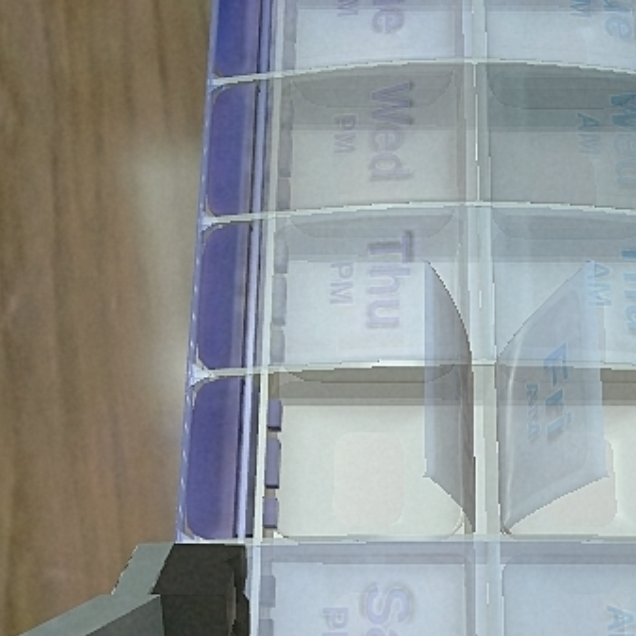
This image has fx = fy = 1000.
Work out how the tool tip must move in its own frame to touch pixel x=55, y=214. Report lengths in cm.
8.3 left, 4.0 up, 9.2 forward
